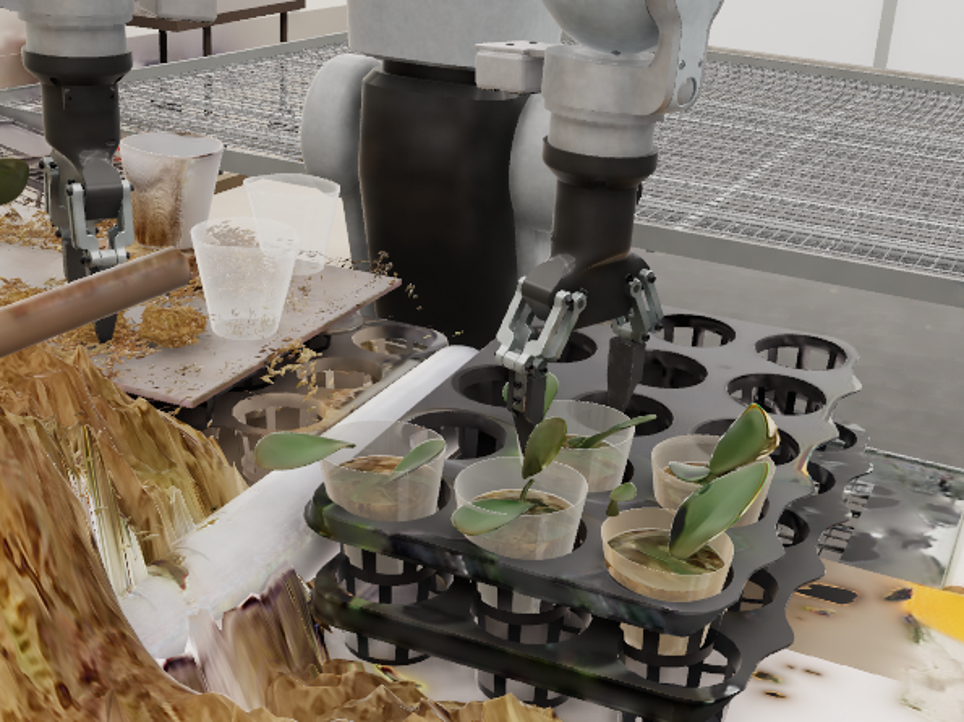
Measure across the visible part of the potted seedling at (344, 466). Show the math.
Actual size ≈ 11.0 cm
Edges: (254, 457), (440, 476)
Size in the image = √((440 - 254)² + (476 - 457)²) = 187 px
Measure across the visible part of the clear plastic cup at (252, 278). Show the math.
Actual size ≈ 6.4 cm
Edges: (201, 278), (291, 278)
Size in the image = 291 - 201 = 90 px
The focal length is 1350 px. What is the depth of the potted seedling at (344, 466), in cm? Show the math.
Depth = focal length · actual size / size in the image = 1350 · 11.0 / 187 = 79.4 cm
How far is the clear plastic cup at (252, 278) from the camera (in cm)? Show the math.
Depth = focal length · actual size / size in the image = 1350 · 6.4 / 90 = 96.0 cm
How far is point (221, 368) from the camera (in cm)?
93.4
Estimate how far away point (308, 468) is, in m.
0.876
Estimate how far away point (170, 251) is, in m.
0.726
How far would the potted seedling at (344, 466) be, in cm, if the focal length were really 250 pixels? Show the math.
Depth = focal length · actual size / size in the image = 250 · 11.0 / 187 = 14.7 cm
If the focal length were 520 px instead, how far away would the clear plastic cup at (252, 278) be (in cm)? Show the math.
Depth = focal length · actual size / size in the image = 520 · 6.4 / 90 = 37.0 cm
